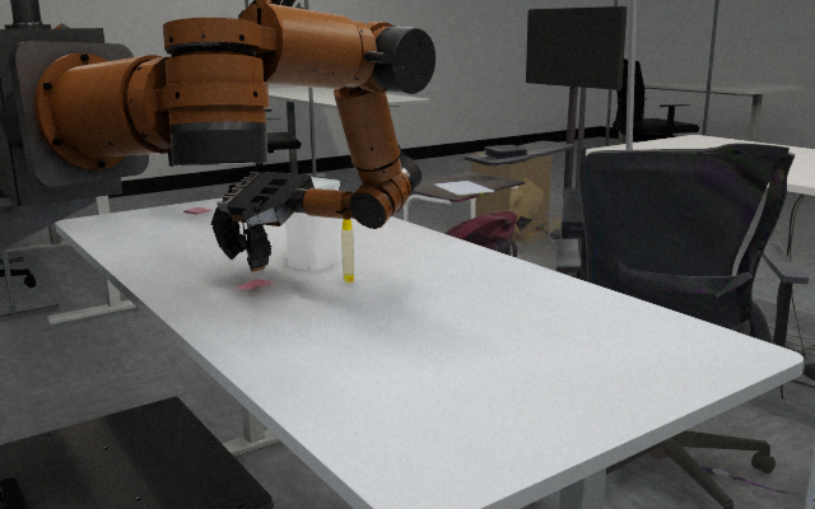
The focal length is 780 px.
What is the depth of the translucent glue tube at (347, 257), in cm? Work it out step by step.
Actual size ~ 10.7 cm
Edge pixels: (347, 230), (347, 282)
Size in the image = 282 - 230 = 52 px
Depth = focal length * actual size / size in the image = 780 * 10.7 / 52 = 160.5 cm
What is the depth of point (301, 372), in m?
1.167
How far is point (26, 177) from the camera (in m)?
1.202
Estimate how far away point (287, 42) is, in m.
1.020
